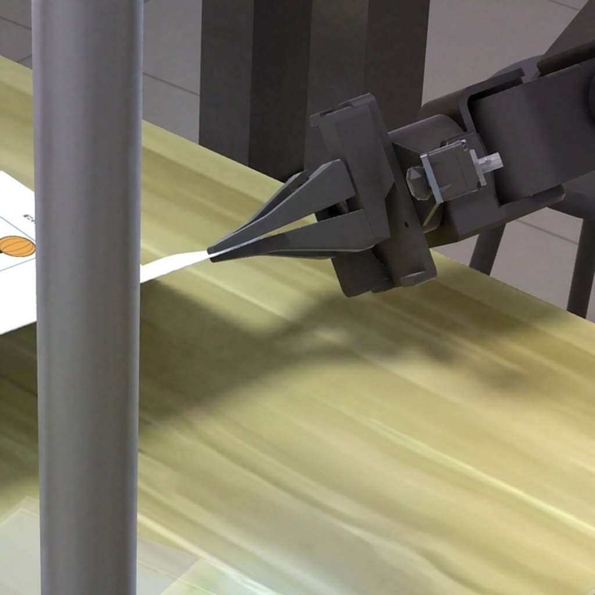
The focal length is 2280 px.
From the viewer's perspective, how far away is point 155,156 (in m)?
1.398

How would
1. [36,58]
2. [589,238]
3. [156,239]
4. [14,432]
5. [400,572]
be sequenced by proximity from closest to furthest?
[36,58]
[400,572]
[14,432]
[156,239]
[589,238]

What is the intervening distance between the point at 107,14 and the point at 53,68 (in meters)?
0.016

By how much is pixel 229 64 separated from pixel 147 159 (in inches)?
8.58

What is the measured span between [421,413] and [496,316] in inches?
4.24

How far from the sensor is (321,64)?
154.1 centimetres

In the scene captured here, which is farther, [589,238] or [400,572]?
[589,238]

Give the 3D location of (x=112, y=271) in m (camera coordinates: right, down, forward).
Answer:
(-0.038, -0.005, 0.463)

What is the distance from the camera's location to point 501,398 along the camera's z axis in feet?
3.905

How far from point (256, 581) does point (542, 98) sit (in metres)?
0.324

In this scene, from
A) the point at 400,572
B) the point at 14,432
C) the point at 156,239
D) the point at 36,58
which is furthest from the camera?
the point at 156,239

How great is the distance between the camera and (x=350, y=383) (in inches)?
47.07

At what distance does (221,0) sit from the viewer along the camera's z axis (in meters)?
1.572

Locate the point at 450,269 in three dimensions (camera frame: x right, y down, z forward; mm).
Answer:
(87, -16, 1299)

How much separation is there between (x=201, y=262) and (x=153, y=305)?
0.055m

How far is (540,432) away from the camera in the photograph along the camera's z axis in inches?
45.91

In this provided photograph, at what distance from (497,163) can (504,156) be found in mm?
86

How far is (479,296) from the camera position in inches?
50.24

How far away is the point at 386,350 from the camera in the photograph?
122.5 cm

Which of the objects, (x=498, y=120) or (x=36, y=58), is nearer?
(x=36, y=58)

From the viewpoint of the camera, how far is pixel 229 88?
1602 millimetres

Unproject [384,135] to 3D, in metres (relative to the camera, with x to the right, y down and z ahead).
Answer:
(0.045, -0.083, 1.173)

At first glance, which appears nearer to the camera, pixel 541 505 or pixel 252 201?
pixel 541 505
